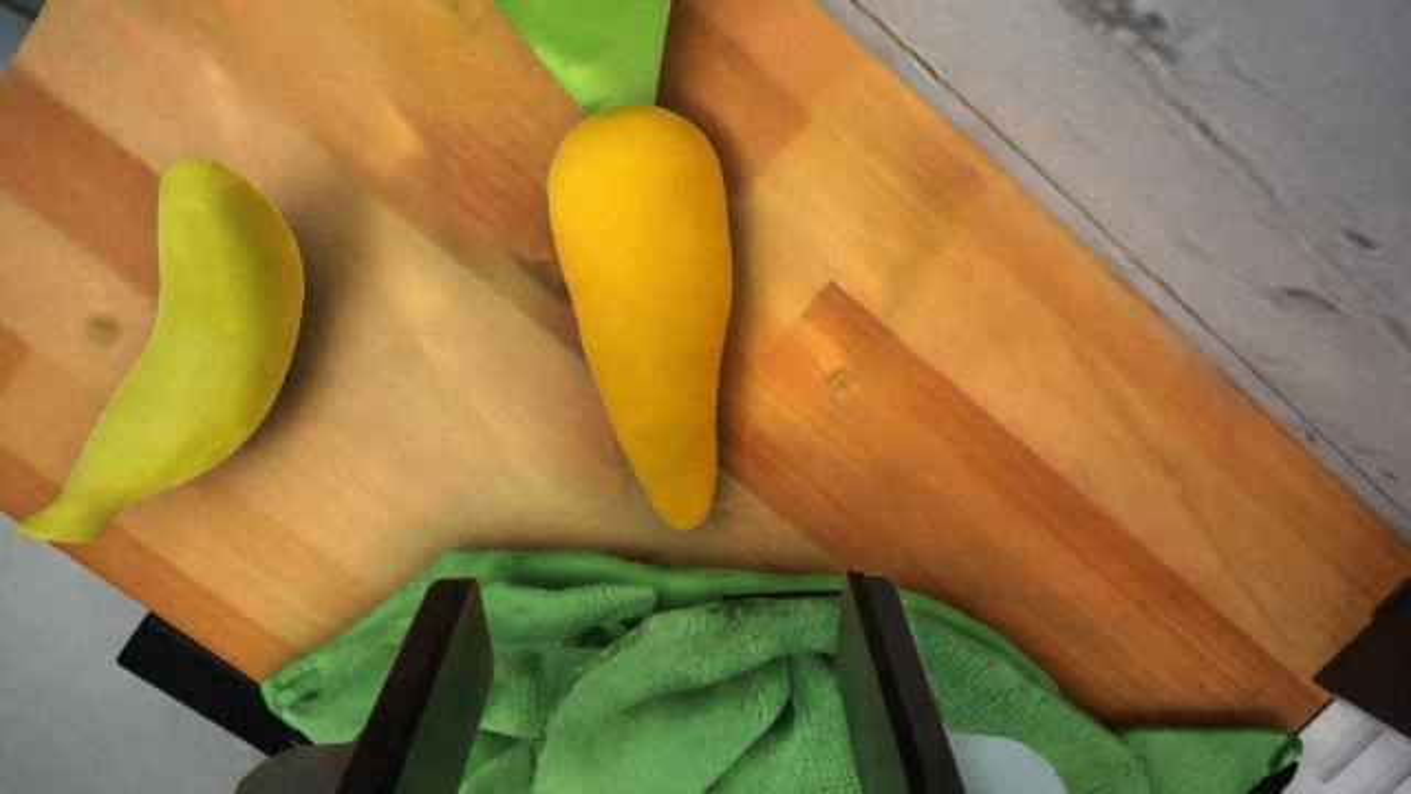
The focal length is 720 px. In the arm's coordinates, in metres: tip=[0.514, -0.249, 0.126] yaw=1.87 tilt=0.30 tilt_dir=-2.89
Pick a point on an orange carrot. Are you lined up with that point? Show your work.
Orange carrot: at (638, 234)
Where the gripper would land: (674, 483)
Offset right in the picture ≈ -0.007 m
Offset up in the picture ≈ 0.061 m
Picture right, in the arm's axes = (cos(yaw), sin(yaw)) = (cos(1.87), sin(1.87)) = (-0.295, 0.956)
Picture up, in the arm's axes = (-sin(yaw), cos(yaw)) = (-0.956, -0.295)
Move = offset right × picture right + offset up × picture up = -0.007 × (-0.295, 0.956) + 0.061 × (-0.956, -0.295) = (-0.056, -0.025) m
Target = tip + move = (0.514, -0.249) + (-0.056, -0.025) = (0.458, -0.274) m
Length of the move = √((-0.056)² + (-0.025)²) = 0.061 m
Lined up (within 0.02 m)? 0.061 ≥ 0.02, so no
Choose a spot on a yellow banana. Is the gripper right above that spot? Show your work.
Yellow banana: at (179, 411)
Where the gripper would land: (674, 483)
Offset right in the picture ≈ -0.115 m
Offset up in the picture ≈ 0.021 m
Picture right, in the arm's axes = (cos(yaw), sin(yaw)) = (cos(1.87), sin(1.87)) = (-0.295, 0.956)
Picture up, in the arm's axes = (-sin(yaw), cos(yaw)) = (-0.956, -0.295)
Move = offset right × picture right + offset up × picture up = -0.115 × (-0.295, 0.956) + 0.021 × (-0.956, -0.295) = (0.014, -0.116) m
Target = tip + move = (0.514, -0.249) + (0.014, -0.116) = (0.528, -0.365) m
Length of the move = √(0.014² + (-0.116)²) = 0.117 m
Lined up (within 0.02 m)? 0.117 ≥ 0.02, so no
